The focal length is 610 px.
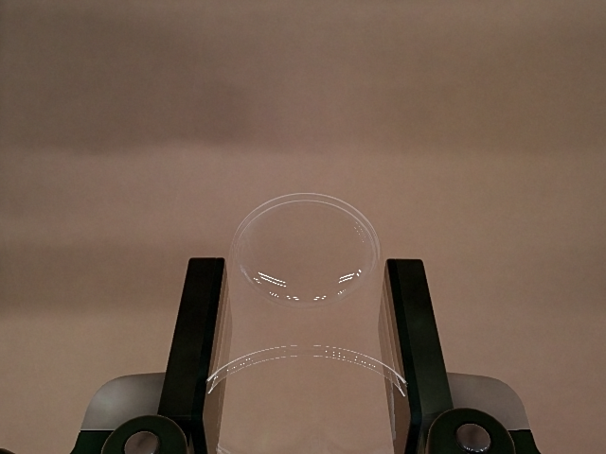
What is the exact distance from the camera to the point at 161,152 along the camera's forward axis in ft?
0.568

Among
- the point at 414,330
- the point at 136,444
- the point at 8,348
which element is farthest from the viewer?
the point at 8,348

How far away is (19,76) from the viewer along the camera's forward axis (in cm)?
15.7

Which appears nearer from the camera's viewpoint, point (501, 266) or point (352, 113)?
point (352, 113)

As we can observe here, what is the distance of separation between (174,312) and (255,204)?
0.056 m

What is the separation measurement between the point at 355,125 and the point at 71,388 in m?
0.157

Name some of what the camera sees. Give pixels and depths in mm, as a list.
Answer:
- beaker (305, 252): 113 mm

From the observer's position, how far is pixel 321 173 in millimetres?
179

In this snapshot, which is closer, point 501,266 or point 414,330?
point 414,330

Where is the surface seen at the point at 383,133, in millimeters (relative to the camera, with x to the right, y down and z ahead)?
(23, -26, 171)

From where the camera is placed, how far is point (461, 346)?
23.0 cm

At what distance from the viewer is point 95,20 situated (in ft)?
0.488

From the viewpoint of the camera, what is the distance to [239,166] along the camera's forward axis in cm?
17.7

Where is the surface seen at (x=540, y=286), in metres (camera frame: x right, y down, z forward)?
(0.082, 0.020, 0.211)

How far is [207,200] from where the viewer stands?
0.604 ft

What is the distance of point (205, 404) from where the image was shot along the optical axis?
0.096 meters

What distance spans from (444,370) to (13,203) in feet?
0.463

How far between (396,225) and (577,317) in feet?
0.273
